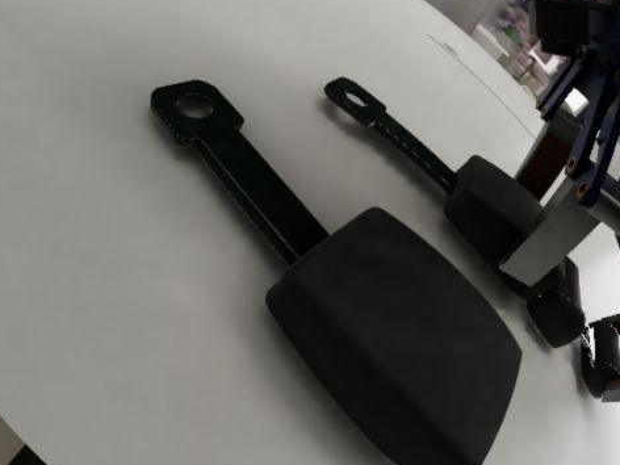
the black seat belt buckle at pixel x=428, y=409 depth from viewpoint:
6cm.
camera-nearest of the spot at x=225, y=1 and the spot at x=392, y=241:
The spot at x=392, y=241.
the spot at x=511, y=448 distance to camera:
10cm.
depth to the spot at x=72, y=137:
8cm.
camera-to-spot at x=247, y=45 distance:
15cm.
farther of the spot at x=354, y=51 and the spot at x=192, y=125:
The spot at x=354, y=51.
direct distance the black seat belt buckle at pixel x=428, y=409–the spot at x=192, y=125:
11cm.
